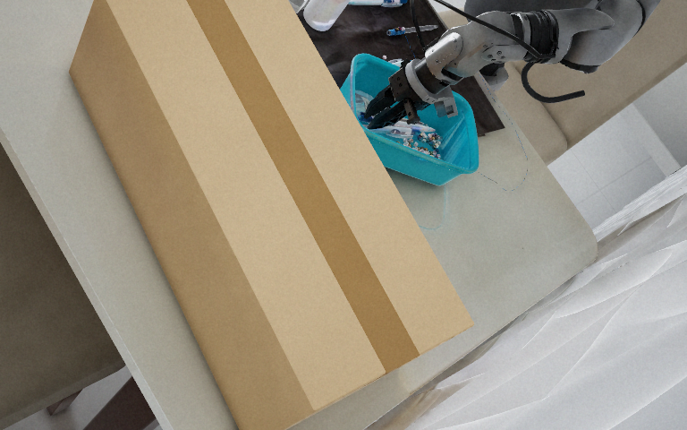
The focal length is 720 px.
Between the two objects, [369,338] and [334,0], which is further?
[334,0]

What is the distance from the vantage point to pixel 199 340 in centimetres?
76.2

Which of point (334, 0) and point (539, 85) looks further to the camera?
point (539, 85)

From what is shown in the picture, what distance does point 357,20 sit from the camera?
1.171 meters

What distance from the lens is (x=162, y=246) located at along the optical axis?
77.3 cm

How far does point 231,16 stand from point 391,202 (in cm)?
27.6

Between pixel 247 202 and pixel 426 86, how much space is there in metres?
0.353

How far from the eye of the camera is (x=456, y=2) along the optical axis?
285.2cm

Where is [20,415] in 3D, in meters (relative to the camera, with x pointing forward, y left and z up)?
(0.987, 0.440, -0.272)

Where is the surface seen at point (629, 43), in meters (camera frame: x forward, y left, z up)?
(1.710, -0.674, 0.404)

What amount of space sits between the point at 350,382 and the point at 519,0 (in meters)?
0.770

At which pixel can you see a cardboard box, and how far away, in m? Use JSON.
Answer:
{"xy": [313, 299], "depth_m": 0.688}

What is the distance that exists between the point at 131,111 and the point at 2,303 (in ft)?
1.339

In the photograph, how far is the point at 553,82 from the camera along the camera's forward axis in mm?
1878

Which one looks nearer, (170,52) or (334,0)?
(170,52)

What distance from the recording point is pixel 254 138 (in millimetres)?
747

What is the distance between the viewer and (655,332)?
0.450 metres

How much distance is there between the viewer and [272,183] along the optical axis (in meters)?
0.731
